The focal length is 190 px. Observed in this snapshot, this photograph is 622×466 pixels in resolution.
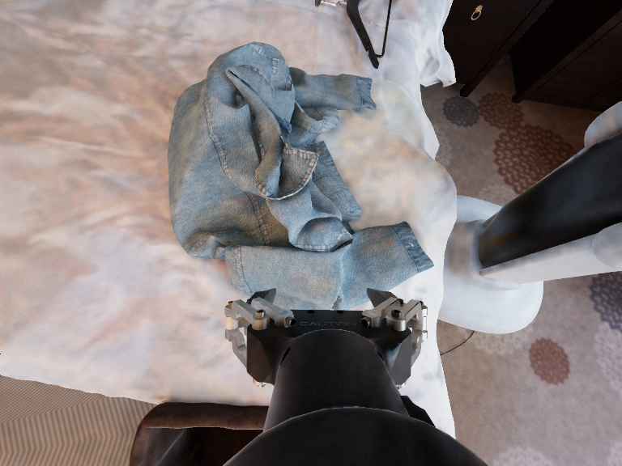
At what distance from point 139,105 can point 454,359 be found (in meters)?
1.50

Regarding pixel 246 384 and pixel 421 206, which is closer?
pixel 246 384

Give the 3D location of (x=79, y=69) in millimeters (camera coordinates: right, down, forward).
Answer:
(-585, -415, 492)

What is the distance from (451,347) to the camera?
941mm

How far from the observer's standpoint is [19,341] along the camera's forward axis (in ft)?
1.09

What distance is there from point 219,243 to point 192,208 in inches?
3.41

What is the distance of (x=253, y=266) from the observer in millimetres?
316

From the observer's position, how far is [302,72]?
45.4 centimetres

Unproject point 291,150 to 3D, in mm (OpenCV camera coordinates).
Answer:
(-25, -109, 255)

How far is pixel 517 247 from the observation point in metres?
0.48

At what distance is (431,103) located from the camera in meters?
1.30

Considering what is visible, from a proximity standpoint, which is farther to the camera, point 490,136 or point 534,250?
point 490,136

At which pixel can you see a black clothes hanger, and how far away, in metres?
(350, 6), 0.578 metres

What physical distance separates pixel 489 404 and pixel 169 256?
141.6 cm

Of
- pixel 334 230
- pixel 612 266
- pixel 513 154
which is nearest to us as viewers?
pixel 334 230

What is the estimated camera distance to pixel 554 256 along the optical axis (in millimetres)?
402

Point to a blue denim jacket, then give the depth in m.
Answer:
(285,182), 0.280 m

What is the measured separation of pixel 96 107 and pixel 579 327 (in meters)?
2.10

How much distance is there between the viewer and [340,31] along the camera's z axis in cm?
57.8
